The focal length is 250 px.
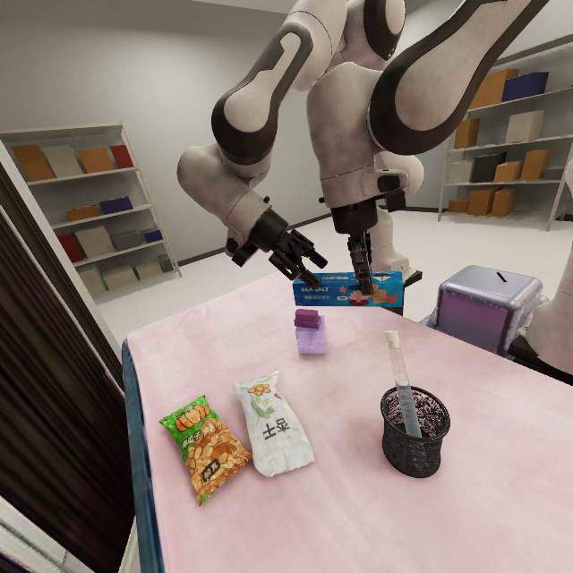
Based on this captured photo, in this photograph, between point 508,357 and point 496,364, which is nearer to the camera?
point 496,364

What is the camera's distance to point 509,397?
0.459 metres

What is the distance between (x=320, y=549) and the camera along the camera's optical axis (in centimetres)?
32.2

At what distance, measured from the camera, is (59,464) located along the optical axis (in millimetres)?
680

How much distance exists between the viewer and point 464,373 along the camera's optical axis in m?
0.519

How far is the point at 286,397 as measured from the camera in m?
0.535

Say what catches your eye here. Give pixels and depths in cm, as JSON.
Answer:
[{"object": "purple toy brick", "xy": [312, 316], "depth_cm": 60.4}, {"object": "black pen holder", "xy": [391, 448], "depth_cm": 38.1}, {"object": "long cylinder", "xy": [408, 421], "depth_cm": 37.9}, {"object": "block", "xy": [318, 341], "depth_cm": 62.1}]

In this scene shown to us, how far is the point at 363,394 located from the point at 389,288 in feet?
0.735

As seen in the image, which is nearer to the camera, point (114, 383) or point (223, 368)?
point (223, 368)

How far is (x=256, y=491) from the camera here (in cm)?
39.0

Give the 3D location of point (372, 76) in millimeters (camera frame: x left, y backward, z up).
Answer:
(-117, -340, 283)

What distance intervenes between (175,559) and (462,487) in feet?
1.316

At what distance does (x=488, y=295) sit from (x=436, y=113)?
2.088ft

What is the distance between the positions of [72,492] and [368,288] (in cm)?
96.8

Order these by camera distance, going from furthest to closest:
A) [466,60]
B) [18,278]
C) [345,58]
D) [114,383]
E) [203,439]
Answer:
[114,383]
[18,278]
[345,58]
[203,439]
[466,60]

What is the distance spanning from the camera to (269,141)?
0.389 meters

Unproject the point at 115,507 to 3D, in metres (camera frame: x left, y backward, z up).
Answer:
(0.570, -0.843, -0.738)

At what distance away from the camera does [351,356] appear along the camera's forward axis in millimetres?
612
